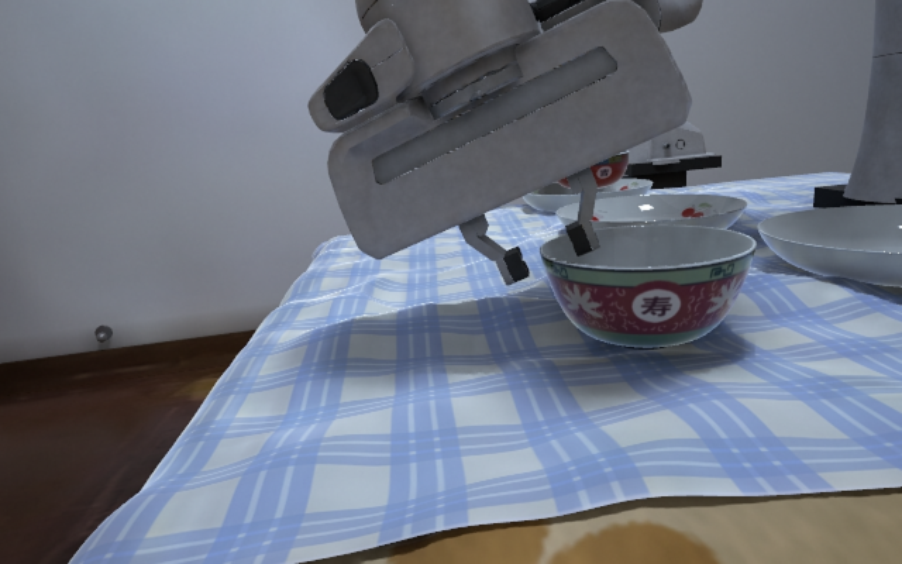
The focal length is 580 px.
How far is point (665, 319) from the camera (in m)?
0.293
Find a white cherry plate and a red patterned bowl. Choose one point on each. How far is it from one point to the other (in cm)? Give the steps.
White cherry plate: at (815, 234), depth ~ 49.8 cm
Red patterned bowl: at (692, 272), depth ~ 28.0 cm
Difference in the image plane ~ 19.9 cm
Depth difference = 49.8 - 28.0 = 21.8 cm
Distance = sqrt(difference in the image plane**2 + depth difference**2) = sqrt(19.9**2 + 21.8**2) = 29.5 cm
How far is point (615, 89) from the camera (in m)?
0.303
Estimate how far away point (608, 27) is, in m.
0.295
